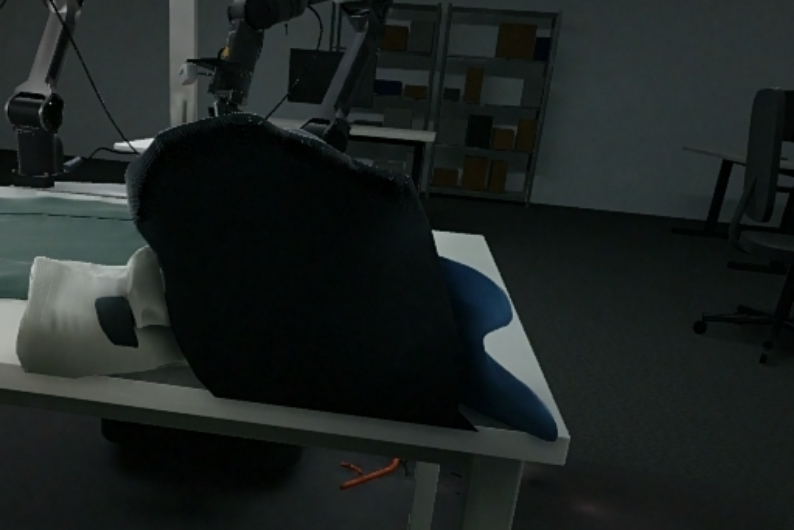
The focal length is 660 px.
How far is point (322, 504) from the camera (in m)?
1.65
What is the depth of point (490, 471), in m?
0.57
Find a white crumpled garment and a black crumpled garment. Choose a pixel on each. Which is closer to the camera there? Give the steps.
White crumpled garment: pixel (70, 352), depth ≈ 53.8 cm
Black crumpled garment: pixel (359, 282), depth ≈ 48.6 cm
Comparison: 48.6 < 53.8
Closer: black crumpled garment
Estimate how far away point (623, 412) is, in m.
2.29
